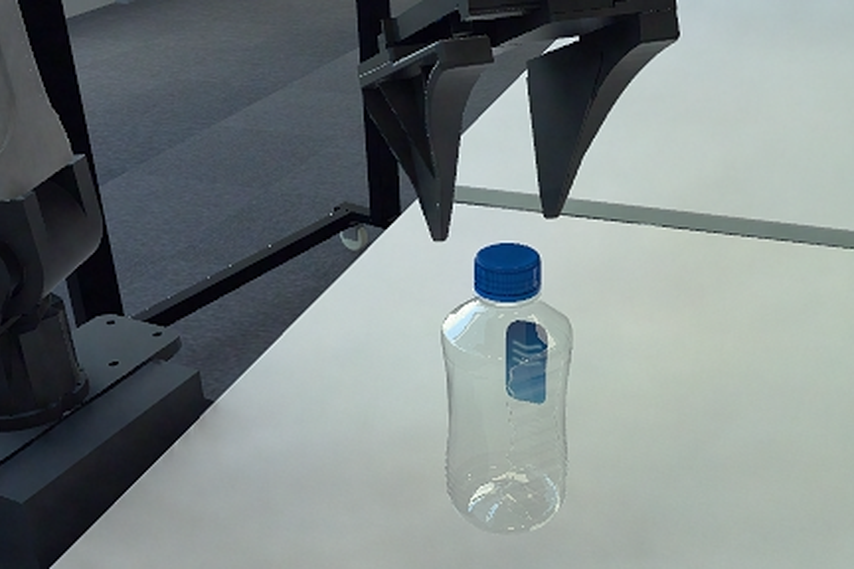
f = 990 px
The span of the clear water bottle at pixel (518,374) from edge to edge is 2.3 inches.
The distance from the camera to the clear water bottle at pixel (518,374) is 18.0 inches.
